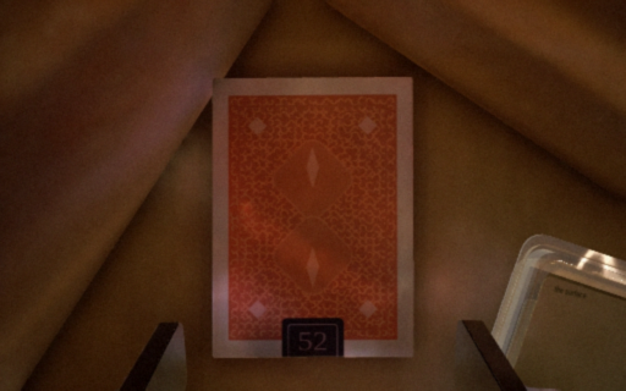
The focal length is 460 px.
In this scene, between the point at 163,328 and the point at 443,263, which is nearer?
the point at 163,328

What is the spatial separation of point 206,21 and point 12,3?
0.216ft

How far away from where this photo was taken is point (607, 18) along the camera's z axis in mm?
93

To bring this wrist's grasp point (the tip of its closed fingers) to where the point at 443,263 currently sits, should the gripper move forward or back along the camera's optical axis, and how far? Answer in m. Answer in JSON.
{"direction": "forward", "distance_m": 0.022}

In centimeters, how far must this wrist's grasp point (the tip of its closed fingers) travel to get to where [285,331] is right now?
1.2

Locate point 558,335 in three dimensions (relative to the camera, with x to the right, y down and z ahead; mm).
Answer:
(78, 44, 147)

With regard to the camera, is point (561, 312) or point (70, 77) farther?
point (561, 312)

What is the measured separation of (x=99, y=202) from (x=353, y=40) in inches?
4.03

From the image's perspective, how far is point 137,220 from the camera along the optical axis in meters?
0.169

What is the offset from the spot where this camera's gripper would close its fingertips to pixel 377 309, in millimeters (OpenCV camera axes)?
(19, -6, 4)

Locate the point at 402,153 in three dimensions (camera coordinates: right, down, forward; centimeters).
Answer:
(2.9, -1.4, 15.0)

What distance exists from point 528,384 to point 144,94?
0.472 ft

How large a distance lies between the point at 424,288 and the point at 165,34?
120 mm

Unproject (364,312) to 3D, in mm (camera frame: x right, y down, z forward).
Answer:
(17, 38, 150)

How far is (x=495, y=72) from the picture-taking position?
0.139 metres

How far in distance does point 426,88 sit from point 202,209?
0.093 metres

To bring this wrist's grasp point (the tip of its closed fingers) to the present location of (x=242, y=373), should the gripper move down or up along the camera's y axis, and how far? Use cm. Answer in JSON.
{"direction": "down", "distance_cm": 2.2}

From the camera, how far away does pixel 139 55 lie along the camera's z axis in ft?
0.346

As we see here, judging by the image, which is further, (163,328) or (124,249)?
(124,249)

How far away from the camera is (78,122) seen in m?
0.099

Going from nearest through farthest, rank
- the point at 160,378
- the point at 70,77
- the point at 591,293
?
the point at 70,77, the point at 160,378, the point at 591,293

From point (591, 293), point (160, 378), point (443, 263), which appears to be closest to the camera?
point (160, 378)

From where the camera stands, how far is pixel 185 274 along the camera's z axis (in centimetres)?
16.9

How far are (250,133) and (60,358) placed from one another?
0.109 m

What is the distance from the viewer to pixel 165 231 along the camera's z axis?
0.169 meters

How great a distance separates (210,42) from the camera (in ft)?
0.454

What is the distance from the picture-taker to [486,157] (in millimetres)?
169
